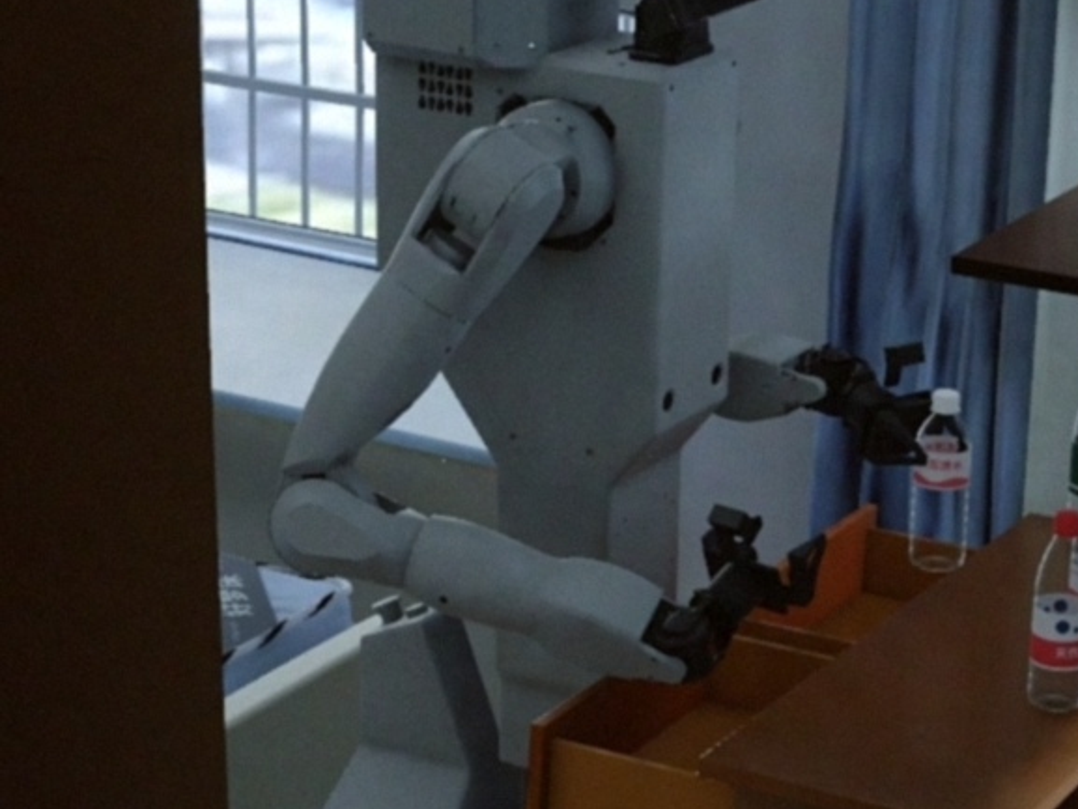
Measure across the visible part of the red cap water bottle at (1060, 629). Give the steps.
Physical size ~ 19.7 cm
Endpoints: (1054, 711), (1068, 538)
Apparent size = sqrt((1068 - 1054)**2 + (711 - 538)**2) = 174 px
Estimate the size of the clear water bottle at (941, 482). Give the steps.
Physical size ~ 18.9 cm
Endpoints: (936, 571), (945, 414)
Apparent size = sqrt((945 - 936)**2 + (571 - 414)**2) = 157 px
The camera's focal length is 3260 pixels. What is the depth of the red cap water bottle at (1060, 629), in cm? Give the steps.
Depth = focal length * physical size / apparent size = 3260 * 19.7 / 174 = 369.1 cm
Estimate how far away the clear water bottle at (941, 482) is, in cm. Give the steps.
Depth = focal length * physical size / apparent size = 3260 * 18.9 / 157 = 392.4 cm
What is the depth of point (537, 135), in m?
3.606
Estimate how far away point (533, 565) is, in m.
3.619
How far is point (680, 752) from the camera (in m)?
3.807
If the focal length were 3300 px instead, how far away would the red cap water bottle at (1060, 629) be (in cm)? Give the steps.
Depth = focal length * physical size / apparent size = 3300 * 19.7 / 174 = 373.6 cm
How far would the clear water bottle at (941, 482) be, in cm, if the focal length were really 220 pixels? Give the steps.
Depth = focal length * physical size / apparent size = 220 * 18.9 / 157 = 26.5 cm
